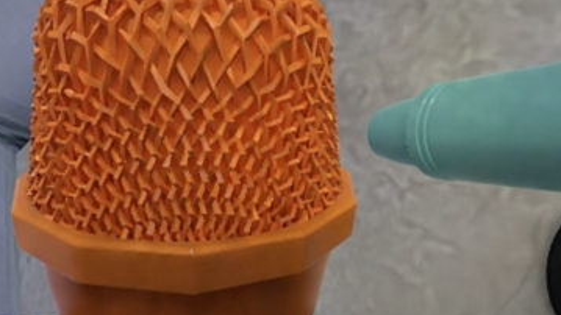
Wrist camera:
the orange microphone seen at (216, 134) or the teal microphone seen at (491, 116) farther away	The teal microphone
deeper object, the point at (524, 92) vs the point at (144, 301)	The point at (524, 92)
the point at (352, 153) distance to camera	15.3 inches
